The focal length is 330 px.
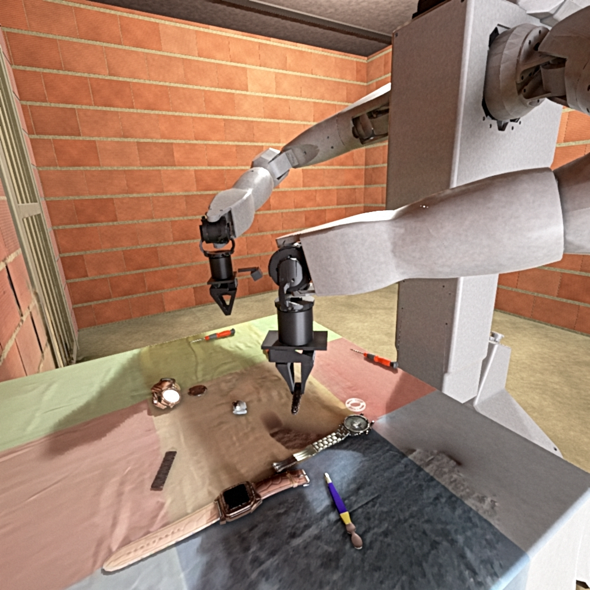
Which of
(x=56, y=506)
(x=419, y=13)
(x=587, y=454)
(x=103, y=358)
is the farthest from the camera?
(x=587, y=454)

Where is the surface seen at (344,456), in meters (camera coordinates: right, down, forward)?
(0.075, 0.241, 0.499)

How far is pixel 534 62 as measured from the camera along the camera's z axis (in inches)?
22.16

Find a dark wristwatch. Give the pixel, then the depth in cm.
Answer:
(363, 426), 54.8 cm

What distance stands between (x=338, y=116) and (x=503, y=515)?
962mm

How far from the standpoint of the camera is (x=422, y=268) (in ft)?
1.246

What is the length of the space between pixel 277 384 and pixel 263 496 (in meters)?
0.273

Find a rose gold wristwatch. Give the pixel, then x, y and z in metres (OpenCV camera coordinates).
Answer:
[169, 394], at (-0.242, 0.191, 0.640)

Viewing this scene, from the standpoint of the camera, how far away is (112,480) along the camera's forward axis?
1.551 feet

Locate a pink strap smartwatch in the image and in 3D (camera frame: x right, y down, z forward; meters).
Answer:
[239,506], at (-0.068, 0.261, 0.411)

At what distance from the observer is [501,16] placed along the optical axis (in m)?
0.605

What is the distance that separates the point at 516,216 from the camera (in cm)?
31.3

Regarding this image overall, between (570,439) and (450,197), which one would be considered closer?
(450,197)

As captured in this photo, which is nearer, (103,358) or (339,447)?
(339,447)

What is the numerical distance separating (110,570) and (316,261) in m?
0.416

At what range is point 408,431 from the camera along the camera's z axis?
54.4 cm

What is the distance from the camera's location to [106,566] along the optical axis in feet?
1.179

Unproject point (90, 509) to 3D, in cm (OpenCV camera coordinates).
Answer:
(-26.4, 27.7, 43.0)

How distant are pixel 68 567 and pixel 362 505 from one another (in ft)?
1.110

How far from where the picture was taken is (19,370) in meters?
1.110
